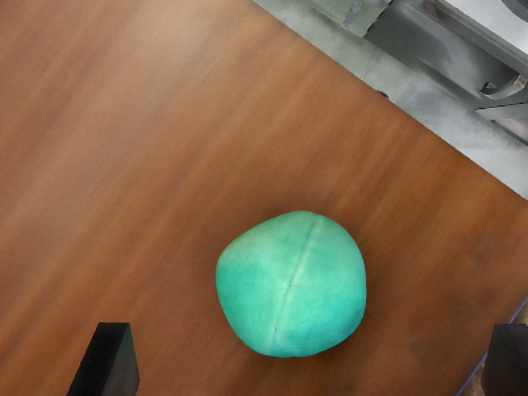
The side offset from the fingertips to the spot at column 62, row 297 works out to 12 cm left.
The forward distance from the fingertips along the approach axis to the green plushy is 4 cm.
The forward distance from the fingertips along the approach axis to the spot at column 62, row 297 is 8 cm.
